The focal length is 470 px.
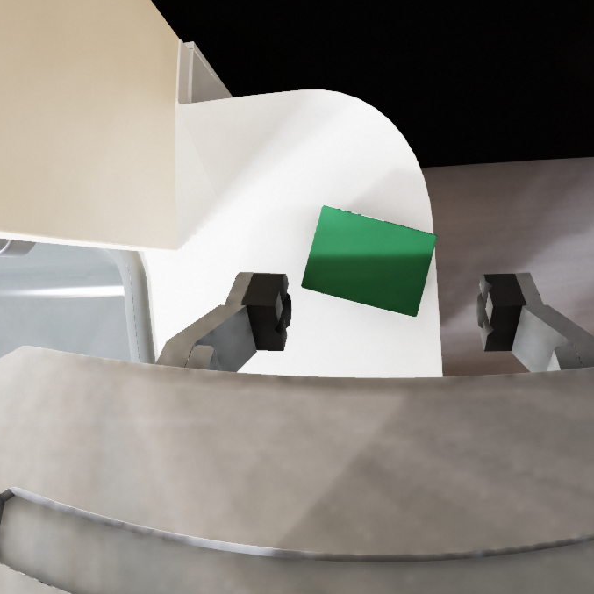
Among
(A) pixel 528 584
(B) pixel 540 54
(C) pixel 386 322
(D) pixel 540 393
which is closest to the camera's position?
(A) pixel 528 584

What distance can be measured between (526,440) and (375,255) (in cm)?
7.8

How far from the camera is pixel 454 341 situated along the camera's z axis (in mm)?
714

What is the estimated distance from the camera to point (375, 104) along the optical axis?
2.291ft

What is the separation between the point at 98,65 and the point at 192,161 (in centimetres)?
6.9

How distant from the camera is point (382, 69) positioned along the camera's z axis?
2.271ft

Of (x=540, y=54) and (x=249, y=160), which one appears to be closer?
(x=249, y=160)

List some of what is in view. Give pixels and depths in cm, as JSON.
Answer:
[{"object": "green block", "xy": [372, 272], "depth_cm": 13.9}]

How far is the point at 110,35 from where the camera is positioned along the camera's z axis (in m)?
0.122

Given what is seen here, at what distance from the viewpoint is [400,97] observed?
2.270ft

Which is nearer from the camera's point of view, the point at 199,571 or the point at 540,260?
the point at 199,571

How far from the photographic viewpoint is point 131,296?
0.609 feet

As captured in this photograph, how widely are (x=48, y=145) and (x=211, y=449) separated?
0.078 metres

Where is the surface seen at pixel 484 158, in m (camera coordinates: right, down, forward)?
(0.301, -0.220, 0.681)

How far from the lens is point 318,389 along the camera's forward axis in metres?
0.091

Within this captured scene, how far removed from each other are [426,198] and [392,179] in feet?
0.051

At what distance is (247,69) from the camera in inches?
28.42

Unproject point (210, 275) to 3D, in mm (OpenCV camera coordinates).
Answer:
(-35, -8, 186)
